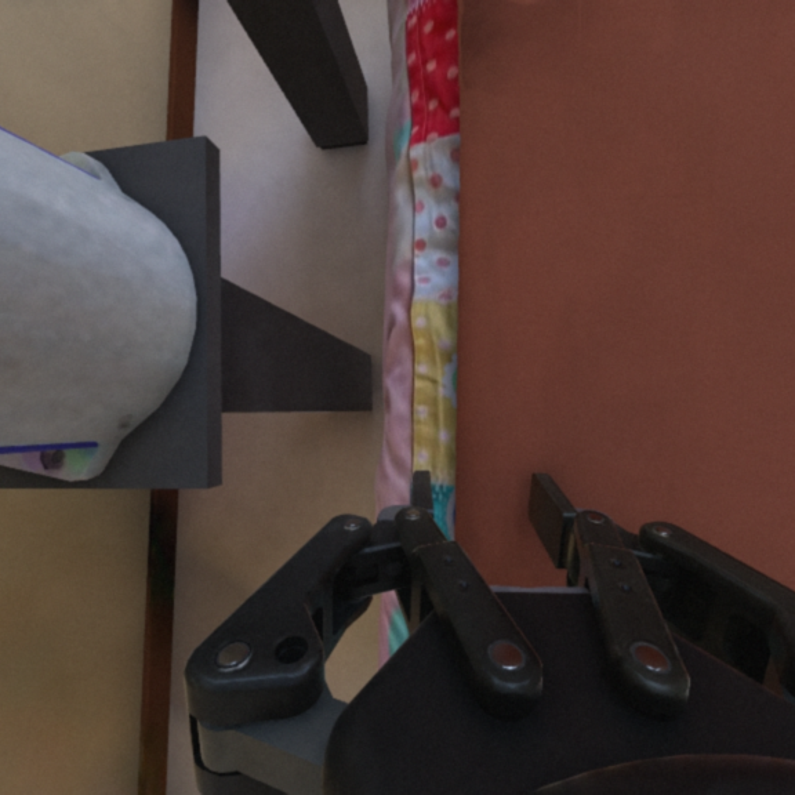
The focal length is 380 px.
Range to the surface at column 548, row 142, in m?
0.185 m.
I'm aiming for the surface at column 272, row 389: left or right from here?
Left.
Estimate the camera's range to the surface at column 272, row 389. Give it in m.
0.389 m.
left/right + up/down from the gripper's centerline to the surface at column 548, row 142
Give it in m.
Right: 0.038 m; up: 0.159 m.
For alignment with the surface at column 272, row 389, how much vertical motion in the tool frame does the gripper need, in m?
Up: 0.002 m.
